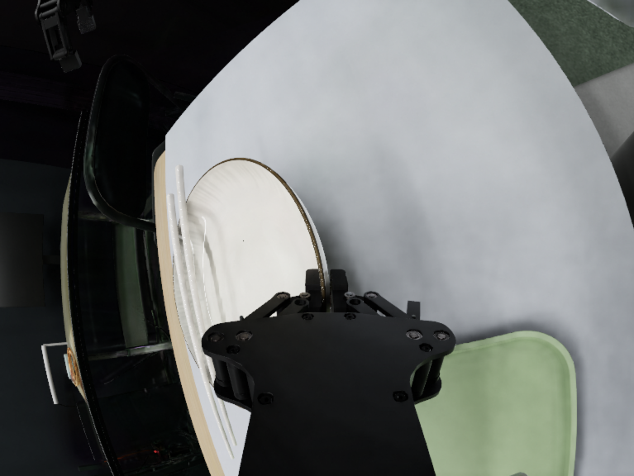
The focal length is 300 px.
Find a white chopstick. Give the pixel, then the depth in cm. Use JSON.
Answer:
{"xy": [169, 201], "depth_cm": 24.8}

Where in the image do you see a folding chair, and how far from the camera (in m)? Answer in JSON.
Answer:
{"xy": [115, 146], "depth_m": 0.512}

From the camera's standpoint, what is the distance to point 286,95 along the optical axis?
273mm

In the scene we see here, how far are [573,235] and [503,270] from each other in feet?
0.164

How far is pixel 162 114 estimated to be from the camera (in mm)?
1189

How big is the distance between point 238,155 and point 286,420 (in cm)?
29.6

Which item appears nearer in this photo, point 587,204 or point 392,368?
point 392,368

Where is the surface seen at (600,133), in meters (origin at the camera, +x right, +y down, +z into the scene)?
(0.492, -0.182, 0.325)

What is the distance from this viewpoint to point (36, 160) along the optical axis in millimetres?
854

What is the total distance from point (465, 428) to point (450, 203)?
0.510ft

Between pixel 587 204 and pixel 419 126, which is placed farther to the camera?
pixel 419 126

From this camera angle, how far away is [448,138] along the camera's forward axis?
17.9cm

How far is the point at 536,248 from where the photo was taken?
144mm

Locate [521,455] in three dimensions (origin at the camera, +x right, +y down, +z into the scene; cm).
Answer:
(13.9, 14.8, 12.9)

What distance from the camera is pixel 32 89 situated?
2.205 ft

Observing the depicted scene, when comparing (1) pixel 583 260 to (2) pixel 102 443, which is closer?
(1) pixel 583 260

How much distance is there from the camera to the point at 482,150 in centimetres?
16.5

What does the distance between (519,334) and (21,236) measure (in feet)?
6.742

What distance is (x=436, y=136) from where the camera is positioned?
18.5 centimetres
